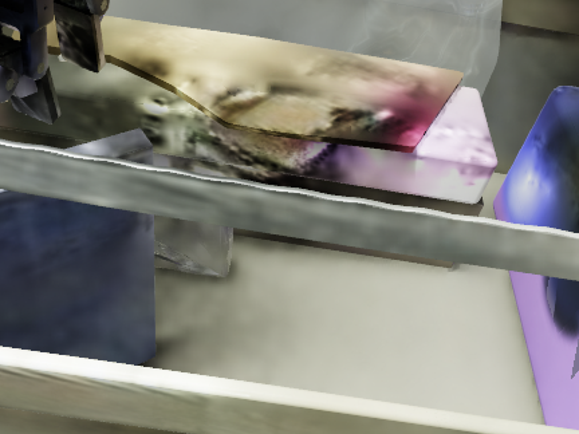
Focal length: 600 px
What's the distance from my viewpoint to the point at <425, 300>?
Approx. 419 millimetres

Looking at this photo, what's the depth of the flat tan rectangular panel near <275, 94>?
Approx. 361 millimetres

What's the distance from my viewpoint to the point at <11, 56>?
Approx. 240 millimetres

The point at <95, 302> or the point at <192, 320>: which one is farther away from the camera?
The point at <192, 320>

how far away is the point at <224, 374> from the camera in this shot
Approx. 361 millimetres

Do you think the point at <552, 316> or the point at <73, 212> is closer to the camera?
The point at <73, 212>

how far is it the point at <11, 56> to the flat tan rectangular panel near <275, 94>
Approx. 160 millimetres

